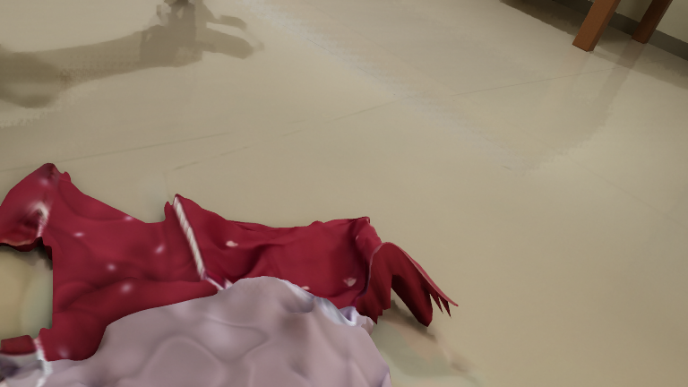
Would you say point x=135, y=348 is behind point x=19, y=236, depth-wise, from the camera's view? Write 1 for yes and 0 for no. 0
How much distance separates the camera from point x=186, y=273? Seen from the camera, point x=186, y=273 lies at a depth of 0.485 m.
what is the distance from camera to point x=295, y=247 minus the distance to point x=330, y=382 The difference in camera distance, point x=295, y=247 minus point x=330, y=382, is 0.141 m.
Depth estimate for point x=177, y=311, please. Point x=177, y=311 is at a depth of 0.427 m.
